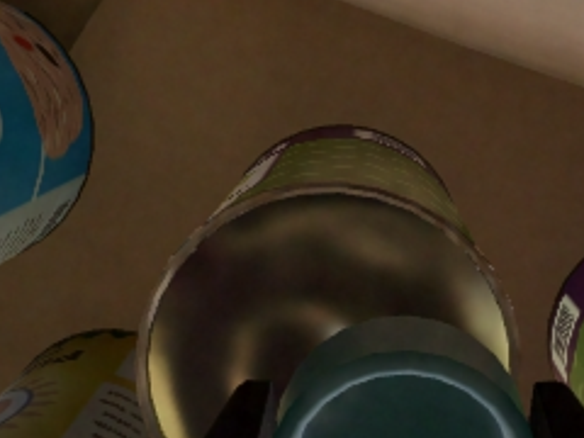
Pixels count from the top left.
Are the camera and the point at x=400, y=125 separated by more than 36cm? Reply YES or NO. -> NO.
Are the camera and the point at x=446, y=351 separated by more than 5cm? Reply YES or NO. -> YES.
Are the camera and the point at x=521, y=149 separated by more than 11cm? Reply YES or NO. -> YES.
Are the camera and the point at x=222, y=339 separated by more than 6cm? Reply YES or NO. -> YES.
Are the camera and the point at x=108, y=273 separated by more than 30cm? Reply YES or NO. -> NO.
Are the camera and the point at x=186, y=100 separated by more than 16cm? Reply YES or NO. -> YES.
